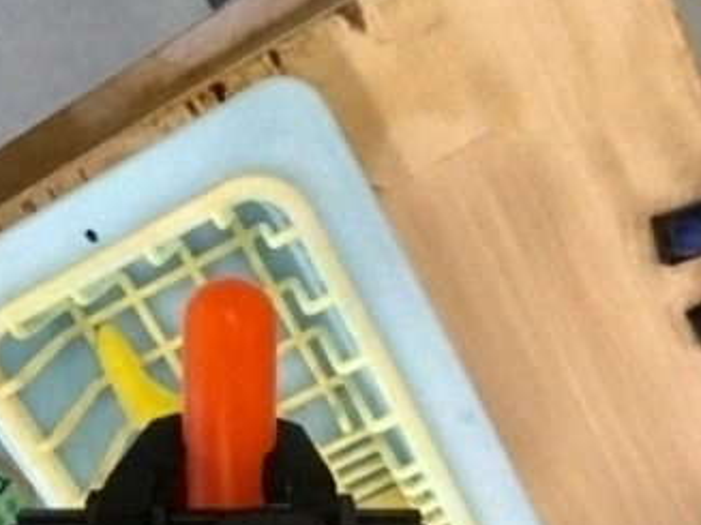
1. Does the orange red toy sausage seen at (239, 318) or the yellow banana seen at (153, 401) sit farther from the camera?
The yellow banana, by depth.
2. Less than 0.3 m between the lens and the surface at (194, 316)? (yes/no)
Yes
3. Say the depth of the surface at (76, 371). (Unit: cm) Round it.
24 cm from the camera.
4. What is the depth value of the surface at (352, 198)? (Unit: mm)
The surface at (352, 198) sits about 199 mm away.
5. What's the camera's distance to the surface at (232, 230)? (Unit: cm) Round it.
It's about 25 cm away.
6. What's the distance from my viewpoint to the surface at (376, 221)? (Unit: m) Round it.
It's roughly 0.20 m from the lens.
